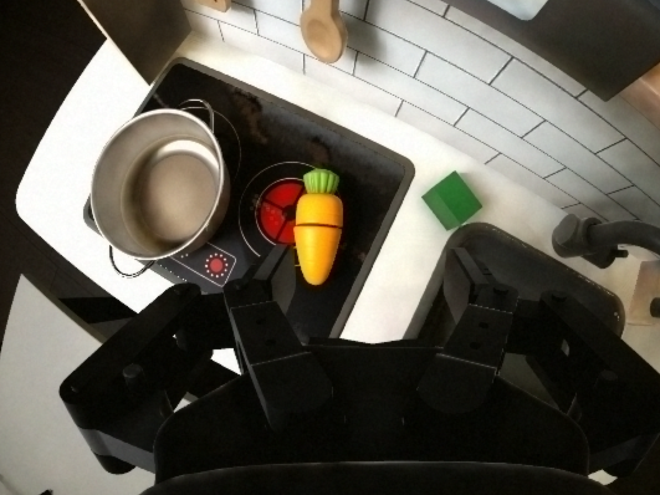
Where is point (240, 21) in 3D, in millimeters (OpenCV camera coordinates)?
(-89, -201, 281)

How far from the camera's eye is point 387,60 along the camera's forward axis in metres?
0.247

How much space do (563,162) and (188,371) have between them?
29.3 cm

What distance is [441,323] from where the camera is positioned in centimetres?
36.9

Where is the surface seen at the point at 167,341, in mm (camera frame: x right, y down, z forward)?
(-44, 25, 90)

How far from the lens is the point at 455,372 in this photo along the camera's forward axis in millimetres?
61

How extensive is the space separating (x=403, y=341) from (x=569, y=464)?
49 millimetres

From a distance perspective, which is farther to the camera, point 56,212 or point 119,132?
point 56,212

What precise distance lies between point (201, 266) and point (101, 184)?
0.375 feet

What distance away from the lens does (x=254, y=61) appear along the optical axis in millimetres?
328

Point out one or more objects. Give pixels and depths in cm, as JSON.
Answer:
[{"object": "tap spout", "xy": [644, 236], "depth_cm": 20.3}, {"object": "wooden spoon", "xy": [315, 23], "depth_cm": 19.7}, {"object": "green block", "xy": [462, 200], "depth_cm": 28.2}, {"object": "toy carrot", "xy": [310, 239], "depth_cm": 27.4}, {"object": "silver metal pot", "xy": [143, 183], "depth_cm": 31.0}]

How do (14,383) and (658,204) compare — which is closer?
(658,204)

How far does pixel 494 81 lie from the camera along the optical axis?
0.208 m

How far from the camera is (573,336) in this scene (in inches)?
3.12

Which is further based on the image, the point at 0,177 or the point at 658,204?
the point at 0,177

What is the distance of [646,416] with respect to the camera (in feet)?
0.162

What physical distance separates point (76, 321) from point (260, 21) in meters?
0.447

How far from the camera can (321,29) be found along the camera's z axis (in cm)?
20.1
